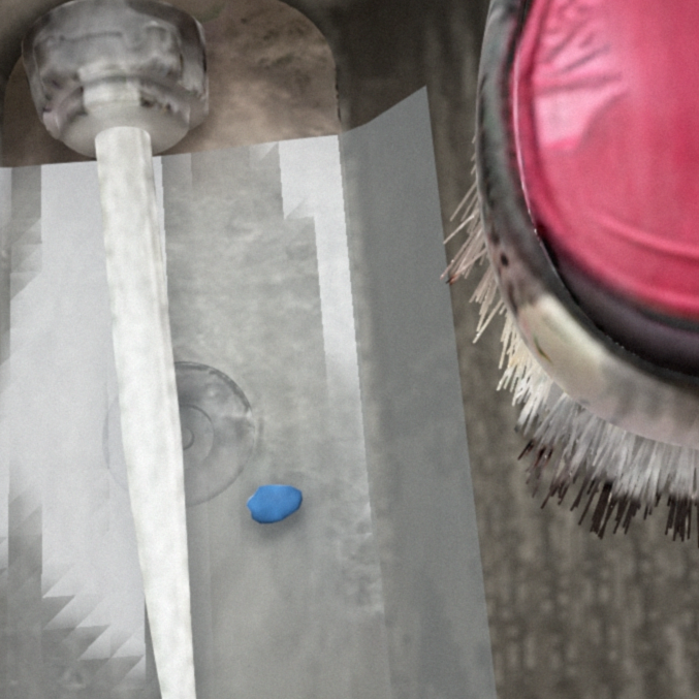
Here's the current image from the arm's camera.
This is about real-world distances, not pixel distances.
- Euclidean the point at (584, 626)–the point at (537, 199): 12 in
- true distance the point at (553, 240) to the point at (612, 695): 12 in
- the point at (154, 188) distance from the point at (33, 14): 6 in
